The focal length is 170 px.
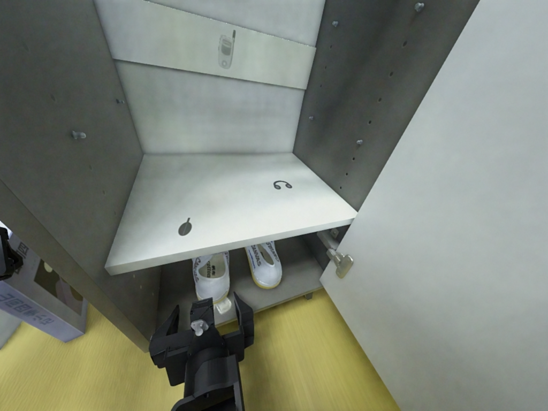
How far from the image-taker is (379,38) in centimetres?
25.4

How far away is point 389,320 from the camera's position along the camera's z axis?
0.268 metres

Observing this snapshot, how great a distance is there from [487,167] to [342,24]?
331 millimetres

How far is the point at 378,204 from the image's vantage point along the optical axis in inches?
10.25

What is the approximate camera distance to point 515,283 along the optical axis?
0.153m

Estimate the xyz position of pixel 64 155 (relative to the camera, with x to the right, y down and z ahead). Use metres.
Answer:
(-0.178, -0.042, 0.148)

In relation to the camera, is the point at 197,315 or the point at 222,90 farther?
the point at 222,90

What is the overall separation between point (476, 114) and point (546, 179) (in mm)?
73

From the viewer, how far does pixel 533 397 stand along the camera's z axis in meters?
0.152

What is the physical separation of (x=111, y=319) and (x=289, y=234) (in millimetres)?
242

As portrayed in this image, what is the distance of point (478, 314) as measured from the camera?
17.7 cm

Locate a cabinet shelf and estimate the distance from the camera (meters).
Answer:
(164, 191), 0.290 meters

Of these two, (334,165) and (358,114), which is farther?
(334,165)

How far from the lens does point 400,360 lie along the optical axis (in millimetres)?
261

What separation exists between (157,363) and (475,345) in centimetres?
38.8

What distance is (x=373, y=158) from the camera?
28.7 centimetres

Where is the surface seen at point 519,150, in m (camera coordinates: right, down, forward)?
(0.199, -0.045, 0.142)

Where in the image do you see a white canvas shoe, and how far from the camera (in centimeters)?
(264, 262), 36.7 centimeters

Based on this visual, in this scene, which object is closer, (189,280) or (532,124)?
(532,124)
